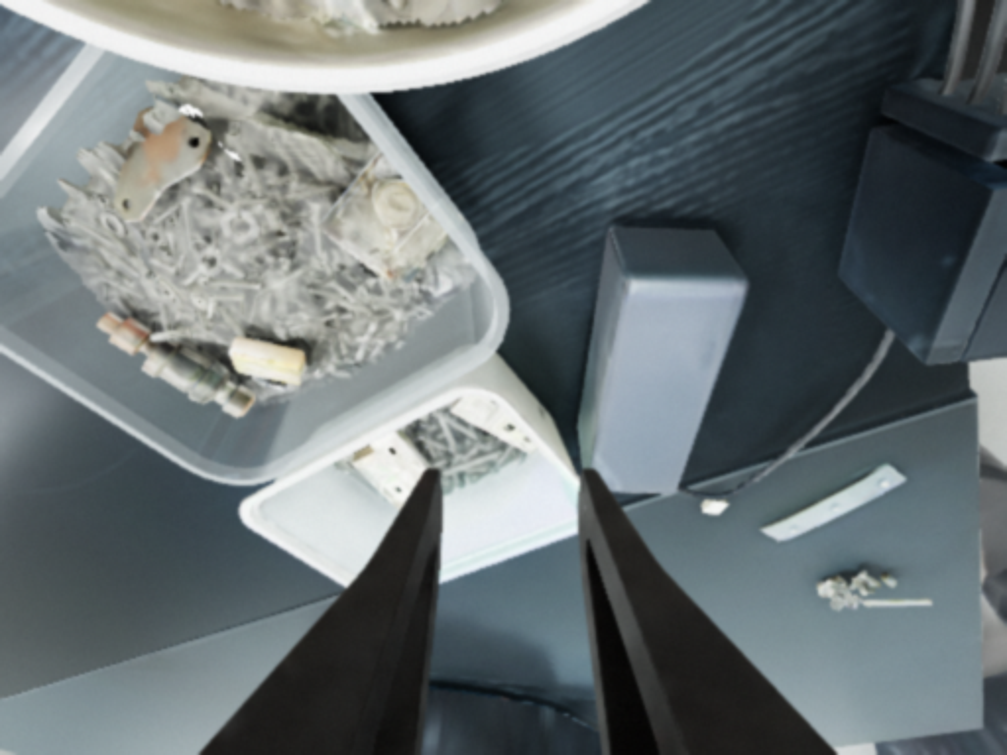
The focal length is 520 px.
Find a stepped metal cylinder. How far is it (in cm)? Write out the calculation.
Pixel: (170, 358)
Endpoints: (167, 379), (184, 346)
Apparent span = √((184 − 167)² + (379 − 346)²) = 37 px
Real span ≈ 1.8 cm
Distance = focal length × real span ÷ apparent span = 520 × 1.8 ÷ 37 = 25.3 cm
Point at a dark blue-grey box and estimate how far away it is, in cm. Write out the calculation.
Pixel: (630, 425)
Endpoints: (641, 493), (682, 230)
Apparent span = √((682 − 641)² + (493 − 230)²) = 266 px
Real span ≈ 13.2 cm
Distance = focal length × real span ÷ apparent span = 520 × 13.2 ÷ 266 = 25.8 cm
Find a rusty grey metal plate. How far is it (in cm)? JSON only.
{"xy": [146, 160], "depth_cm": 20.0}
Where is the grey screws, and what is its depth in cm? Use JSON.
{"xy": [333, 343], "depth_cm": 25.3}
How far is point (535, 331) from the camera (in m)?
0.275
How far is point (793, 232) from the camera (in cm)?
23.7
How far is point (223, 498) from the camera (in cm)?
37.1
